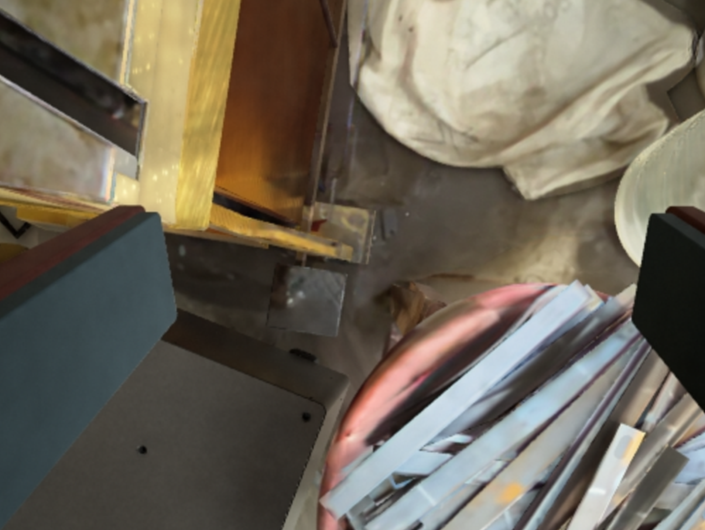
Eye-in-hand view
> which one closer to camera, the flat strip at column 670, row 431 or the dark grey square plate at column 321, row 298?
The flat strip
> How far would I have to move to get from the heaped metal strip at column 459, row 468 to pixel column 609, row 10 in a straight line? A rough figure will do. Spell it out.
Eighty-four centimetres
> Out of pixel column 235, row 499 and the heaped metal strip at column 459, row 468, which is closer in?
The heaped metal strip at column 459, row 468
